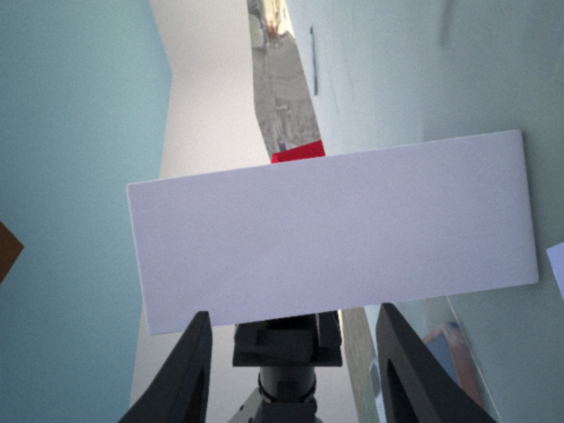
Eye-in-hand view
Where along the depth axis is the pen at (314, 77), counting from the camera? 34.9 inches.
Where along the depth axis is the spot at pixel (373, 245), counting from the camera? 7.2 inches.
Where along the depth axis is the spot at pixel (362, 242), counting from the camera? 7.2 inches.
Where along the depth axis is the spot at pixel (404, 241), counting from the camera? 7.2 inches.
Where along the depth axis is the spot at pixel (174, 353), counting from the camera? 4.1 inches.
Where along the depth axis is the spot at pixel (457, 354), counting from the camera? 10.8 inches.
